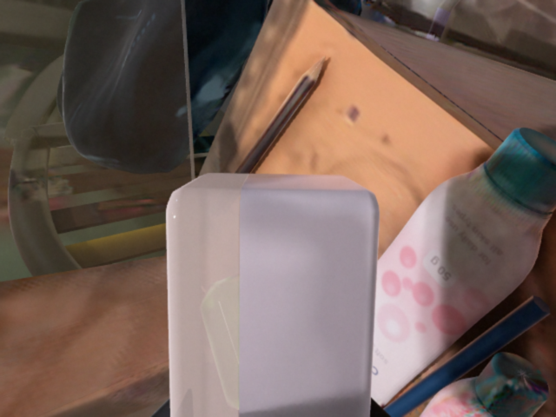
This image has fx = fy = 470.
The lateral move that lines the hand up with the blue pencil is 8.2 cm to the right.
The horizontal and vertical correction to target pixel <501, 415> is 7.9 cm to the right and 4.0 cm down.
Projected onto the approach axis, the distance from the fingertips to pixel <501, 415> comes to 4.1 cm.
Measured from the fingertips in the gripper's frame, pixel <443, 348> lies 6.9 cm to the right, 3.4 cm down and 7.1 cm forward.
